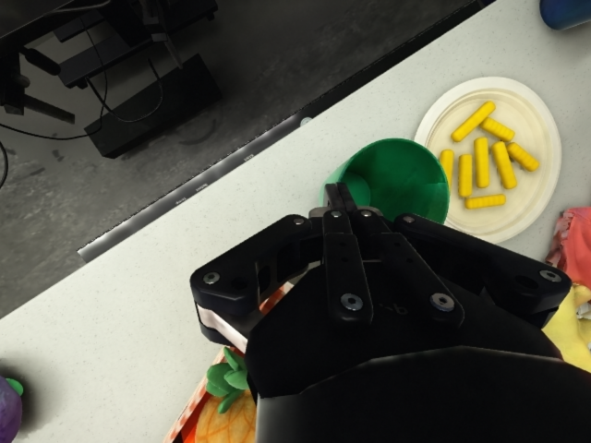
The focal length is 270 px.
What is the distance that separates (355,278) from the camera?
3.22 inches

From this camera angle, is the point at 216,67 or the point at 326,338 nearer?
the point at 326,338

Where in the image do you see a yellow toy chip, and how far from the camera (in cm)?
(521, 153), 30.3 cm

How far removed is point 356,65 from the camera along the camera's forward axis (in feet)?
3.763

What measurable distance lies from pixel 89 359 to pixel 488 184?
0.459 m

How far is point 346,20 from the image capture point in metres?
1.120

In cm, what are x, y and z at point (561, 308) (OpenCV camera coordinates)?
(27.3, 9.0, 28.9)

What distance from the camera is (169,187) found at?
1.072 meters

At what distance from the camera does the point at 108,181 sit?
3.378 feet

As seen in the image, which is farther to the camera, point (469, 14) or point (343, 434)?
point (469, 14)

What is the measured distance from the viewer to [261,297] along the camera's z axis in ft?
0.357

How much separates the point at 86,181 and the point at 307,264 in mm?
1233

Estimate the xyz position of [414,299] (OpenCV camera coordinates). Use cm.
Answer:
(3.3, 2.2, 7.7)

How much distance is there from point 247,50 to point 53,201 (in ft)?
3.197

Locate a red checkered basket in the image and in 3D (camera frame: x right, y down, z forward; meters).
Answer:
(202, 390), at (-0.067, 0.120, 0.187)

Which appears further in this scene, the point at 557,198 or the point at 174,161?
the point at 174,161

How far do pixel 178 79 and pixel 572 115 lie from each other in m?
1.006

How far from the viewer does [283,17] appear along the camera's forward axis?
1076mm

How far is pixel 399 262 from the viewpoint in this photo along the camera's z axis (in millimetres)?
89
